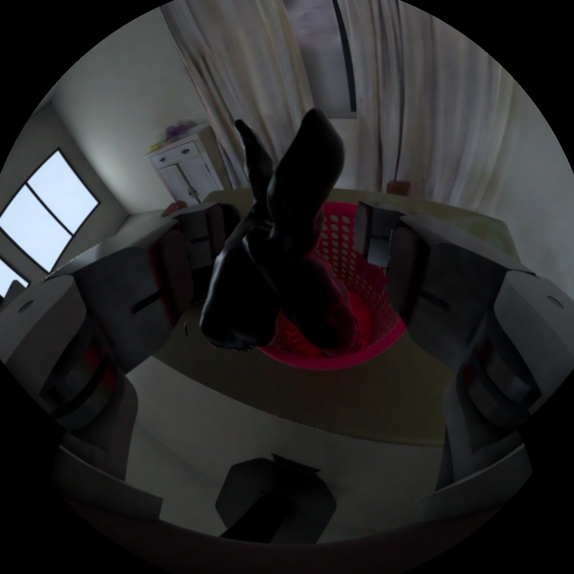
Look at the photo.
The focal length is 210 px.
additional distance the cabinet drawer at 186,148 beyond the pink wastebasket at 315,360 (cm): 101
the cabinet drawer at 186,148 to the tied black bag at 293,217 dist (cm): 165
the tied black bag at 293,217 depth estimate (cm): 15
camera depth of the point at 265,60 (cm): 81
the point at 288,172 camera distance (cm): 13
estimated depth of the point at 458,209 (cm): 59
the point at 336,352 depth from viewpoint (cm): 28
